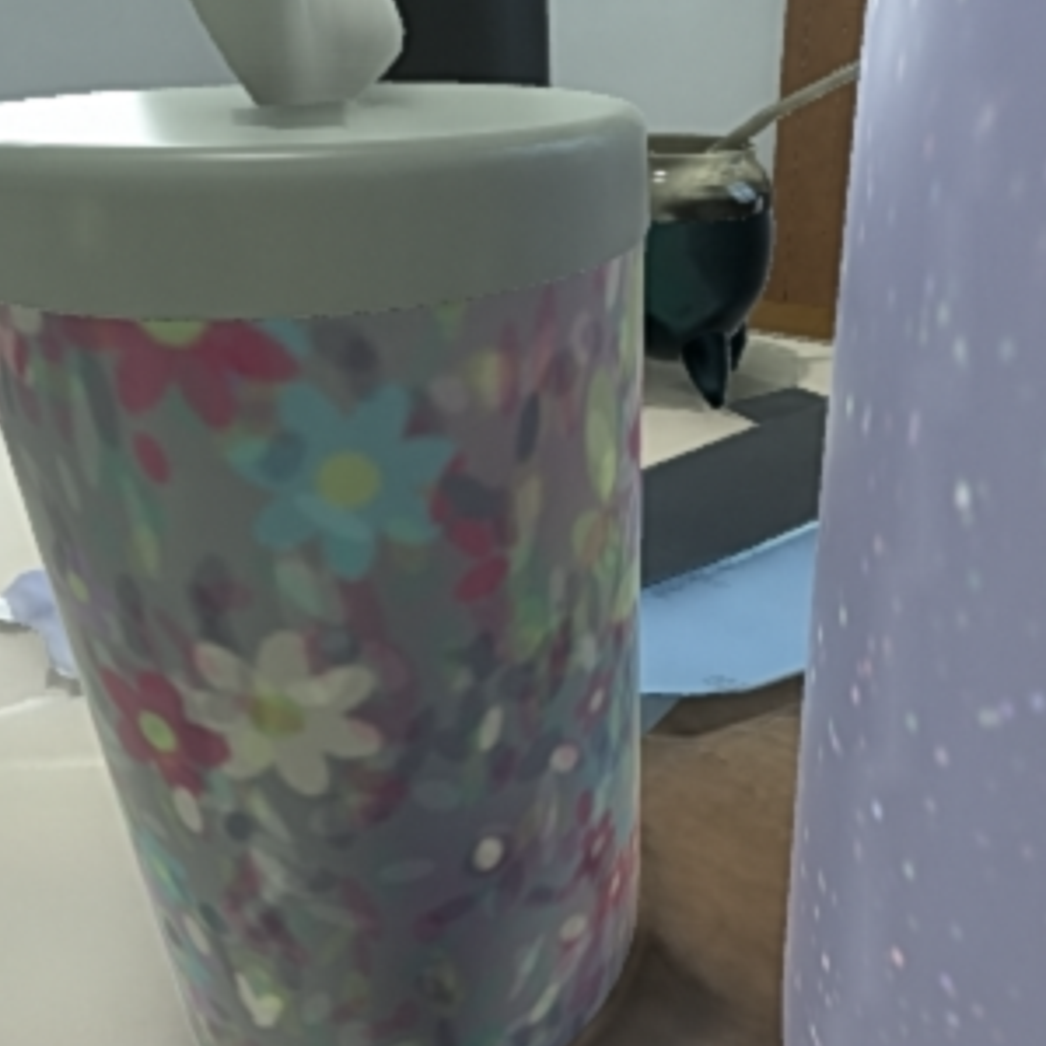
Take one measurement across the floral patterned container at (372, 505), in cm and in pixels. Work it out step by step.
Physical size ≈ 8.3 cm
Opposite edges: (88, 713), (640, 679)
Size in the image = √((640 − 88)² + (713 − 679)²) = 553 px
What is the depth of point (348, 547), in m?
0.114
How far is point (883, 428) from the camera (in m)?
0.096
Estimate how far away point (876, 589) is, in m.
0.103
